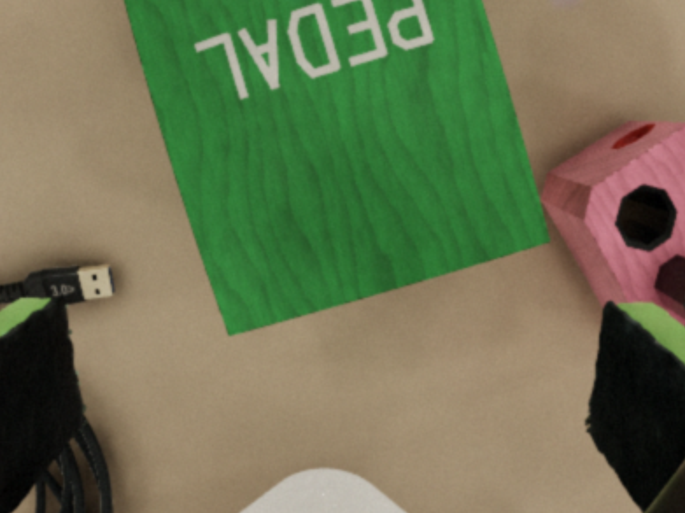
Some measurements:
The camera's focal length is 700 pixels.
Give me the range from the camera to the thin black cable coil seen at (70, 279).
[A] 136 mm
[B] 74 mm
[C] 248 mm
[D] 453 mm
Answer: C
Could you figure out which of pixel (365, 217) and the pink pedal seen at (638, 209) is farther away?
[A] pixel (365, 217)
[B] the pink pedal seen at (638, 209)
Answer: B
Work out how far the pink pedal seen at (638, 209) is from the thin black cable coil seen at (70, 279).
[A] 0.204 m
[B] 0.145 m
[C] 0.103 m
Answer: A
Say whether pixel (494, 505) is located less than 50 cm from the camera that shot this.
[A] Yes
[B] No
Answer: A
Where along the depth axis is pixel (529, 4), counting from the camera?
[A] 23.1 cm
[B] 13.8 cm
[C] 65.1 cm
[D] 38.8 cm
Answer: A
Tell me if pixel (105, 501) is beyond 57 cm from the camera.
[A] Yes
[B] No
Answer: B
